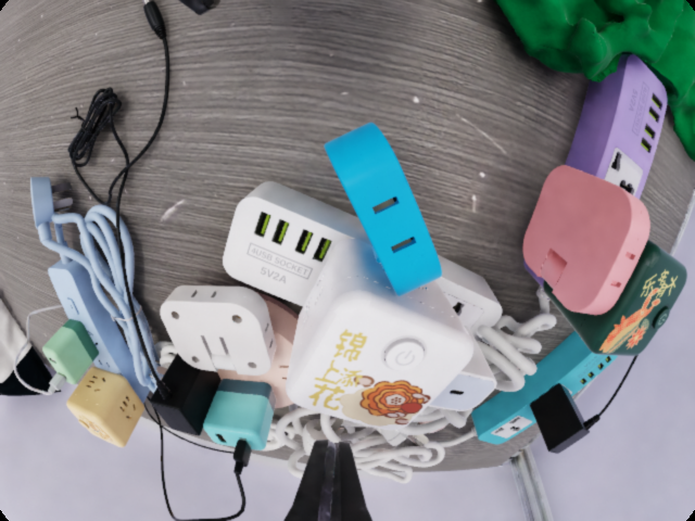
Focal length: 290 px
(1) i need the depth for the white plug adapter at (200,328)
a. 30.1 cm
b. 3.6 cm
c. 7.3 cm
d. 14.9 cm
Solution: d.
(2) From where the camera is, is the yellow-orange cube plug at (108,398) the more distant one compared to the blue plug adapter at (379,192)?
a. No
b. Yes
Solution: b.
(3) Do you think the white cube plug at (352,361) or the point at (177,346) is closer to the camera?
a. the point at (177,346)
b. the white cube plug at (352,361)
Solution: b.
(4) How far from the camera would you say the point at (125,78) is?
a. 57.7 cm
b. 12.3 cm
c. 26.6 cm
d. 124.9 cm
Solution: b.
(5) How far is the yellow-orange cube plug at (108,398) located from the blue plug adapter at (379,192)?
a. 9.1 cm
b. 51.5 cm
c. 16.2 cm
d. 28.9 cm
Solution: d.
